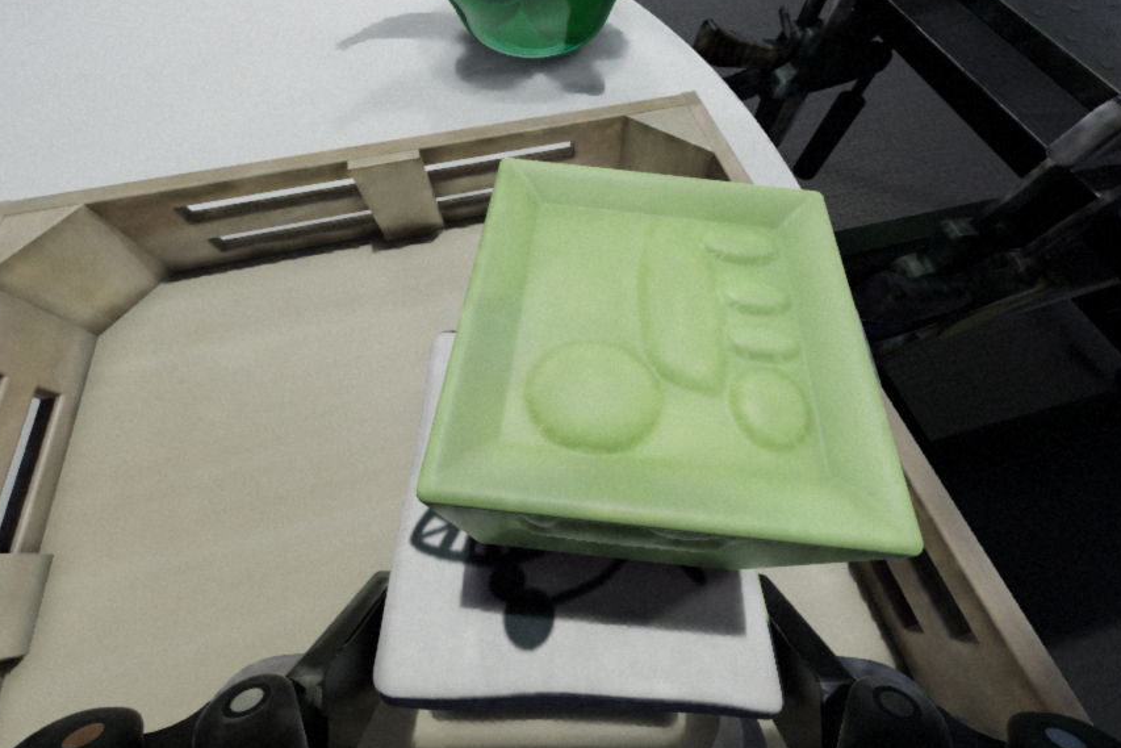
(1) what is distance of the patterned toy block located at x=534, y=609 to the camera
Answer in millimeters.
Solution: Measured from the camera, the patterned toy block located at x=534, y=609 is 86 mm away.
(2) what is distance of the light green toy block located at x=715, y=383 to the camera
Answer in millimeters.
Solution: Measured from the camera, the light green toy block located at x=715, y=383 is 56 mm away.
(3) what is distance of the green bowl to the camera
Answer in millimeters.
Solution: Measured from the camera, the green bowl is 252 mm away.
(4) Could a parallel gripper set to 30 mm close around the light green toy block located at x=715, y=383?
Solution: nope
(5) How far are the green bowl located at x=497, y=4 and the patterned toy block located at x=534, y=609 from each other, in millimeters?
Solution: In the real scene, the green bowl located at x=497, y=4 and the patterned toy block located at x=534, y=609 are separated by 291 mm, point to point.
